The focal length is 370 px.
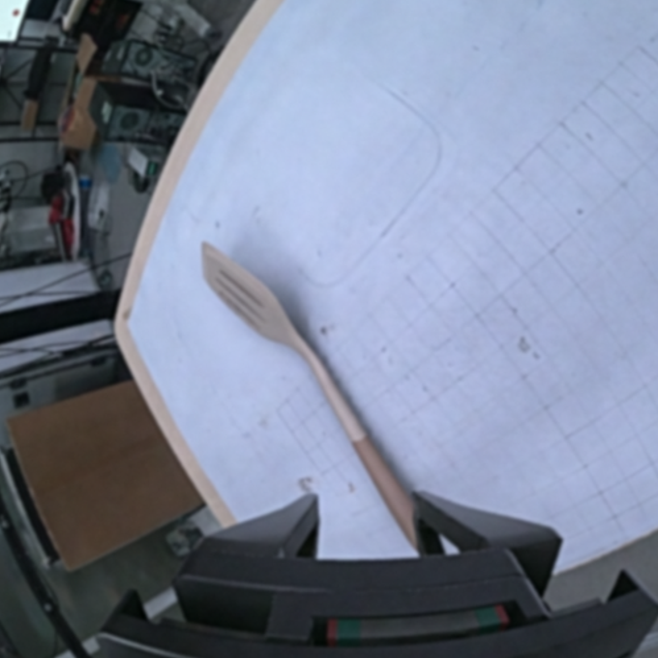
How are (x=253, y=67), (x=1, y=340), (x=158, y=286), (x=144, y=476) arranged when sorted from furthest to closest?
(x=144, y=476) > (x=1, y=340) > (x=158, y=286) > (x=253, y=67)

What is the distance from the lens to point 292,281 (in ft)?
0.951

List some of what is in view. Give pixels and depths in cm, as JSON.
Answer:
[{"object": "slotted spatula", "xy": [396, 499], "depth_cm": 24.5}]

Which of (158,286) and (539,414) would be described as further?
(158,286)

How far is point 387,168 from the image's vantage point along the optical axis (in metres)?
0.224

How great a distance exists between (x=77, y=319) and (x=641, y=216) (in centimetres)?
147.2

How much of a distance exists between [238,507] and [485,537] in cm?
42.3

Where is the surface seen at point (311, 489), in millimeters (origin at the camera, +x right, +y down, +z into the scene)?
(-17, 152, 325)

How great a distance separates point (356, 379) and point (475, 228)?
136 millimetres

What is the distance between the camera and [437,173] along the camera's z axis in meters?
0.205

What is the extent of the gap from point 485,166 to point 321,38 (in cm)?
17.3

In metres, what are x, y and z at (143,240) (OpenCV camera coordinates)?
(-0.267, -0.129, 0.475)

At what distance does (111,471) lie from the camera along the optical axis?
4.698ft

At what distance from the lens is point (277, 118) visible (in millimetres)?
269

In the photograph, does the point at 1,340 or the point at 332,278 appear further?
the point at 1,340

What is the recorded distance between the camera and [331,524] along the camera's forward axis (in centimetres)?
31.9

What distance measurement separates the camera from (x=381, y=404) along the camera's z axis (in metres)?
0.260

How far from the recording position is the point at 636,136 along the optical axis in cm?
12.9
